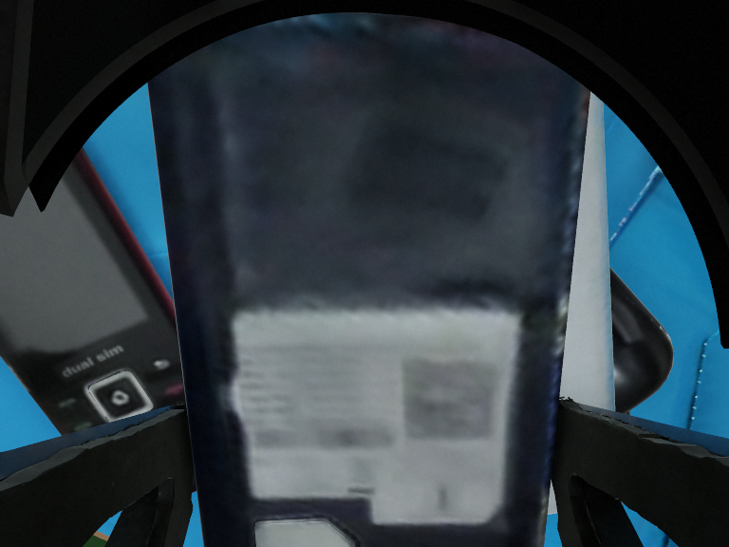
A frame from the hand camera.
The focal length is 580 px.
Find the distance between point column 450, row 285 and the camera. Report lengths in cm. Leave out the unit.
Answer:
8.6
depth of point column 624, row 200
Report lengths in cm. Leave out the unit.
Answer:
16.8
quick q: point column 389, row 268 under 4 centimetres from the cam?
Answer:
no
Can you estimate how far point column 403, row 365 is from point column 624, row 200 in cm? Leave out the unit.
Answer:
11.0
How far away does point column 86, row 295 sit from the point where this was shot in cm? Leave out the unit.
Answer:
16.7
How far does the camera sit from point column 410, row 276 in cm? Leave out the unit.
Answer:
8.6
Depth to point column 573, row 396, please. Report lengths in cm. Leave out the unit.
Answer:
14.0
